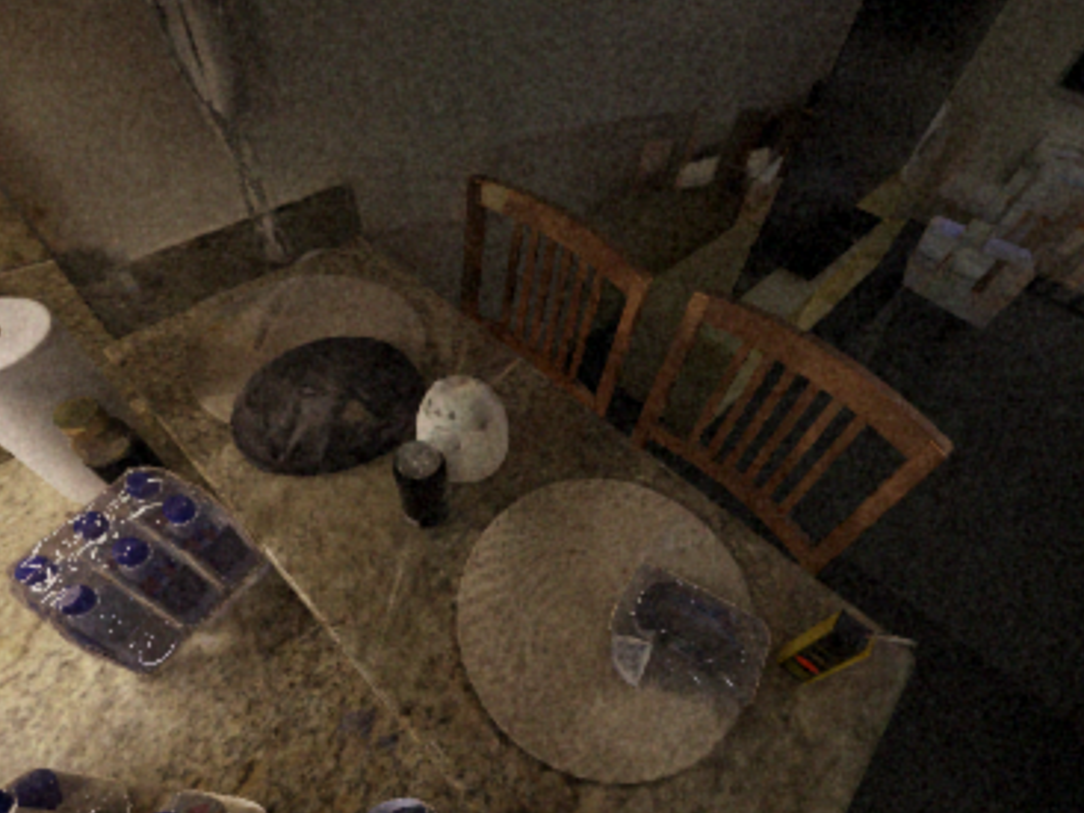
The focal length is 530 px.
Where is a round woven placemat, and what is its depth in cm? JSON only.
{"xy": [559, 580], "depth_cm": 68.4}
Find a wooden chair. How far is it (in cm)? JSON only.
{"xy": [512, 202], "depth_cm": 108.7}
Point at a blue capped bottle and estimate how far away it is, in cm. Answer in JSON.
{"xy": [45, 805], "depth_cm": 49.5}
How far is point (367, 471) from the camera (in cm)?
76.3
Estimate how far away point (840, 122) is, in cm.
143.1
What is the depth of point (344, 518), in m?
0.716
